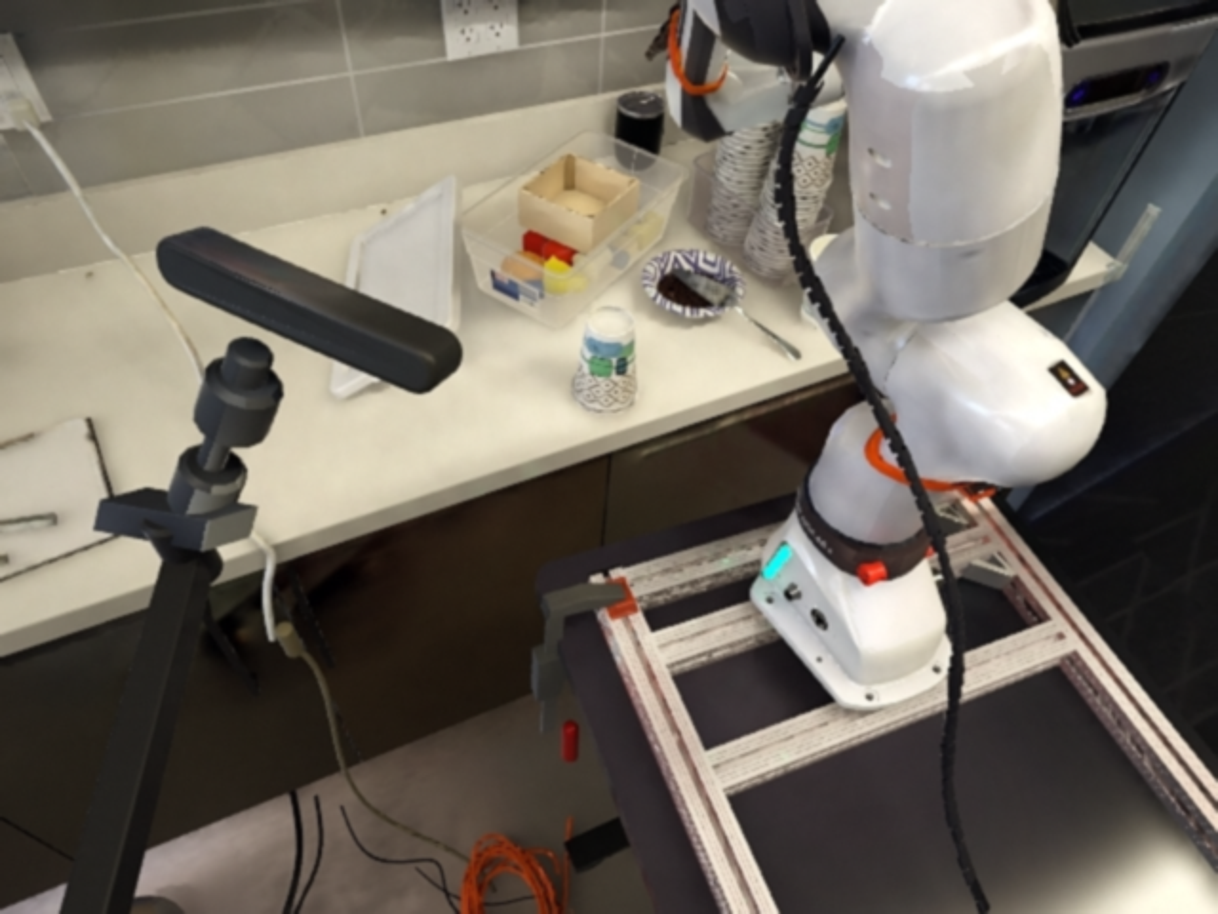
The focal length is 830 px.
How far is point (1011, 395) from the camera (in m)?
0.561
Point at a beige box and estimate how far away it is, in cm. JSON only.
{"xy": [590, 208], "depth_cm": 129.5}
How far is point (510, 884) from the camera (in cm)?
151.7
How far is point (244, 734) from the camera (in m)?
1.274
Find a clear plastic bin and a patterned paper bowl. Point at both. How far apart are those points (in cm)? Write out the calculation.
Clear plastic bin: pixel (503, 282), depth ~ 117.7 cm
Patterned paper bowl: pixel (663, 267), depth ~ 125.1 cm
Gap in the image plane ~ 23.3 cm
Depth gap = 125.1 - 117.7 = 7.4 cm
Straight-line distance = sqrt(gap in the image plane**2 + depth gap**2) = sqrt(23.3**2 + 7.4**2) = 24.4 cm
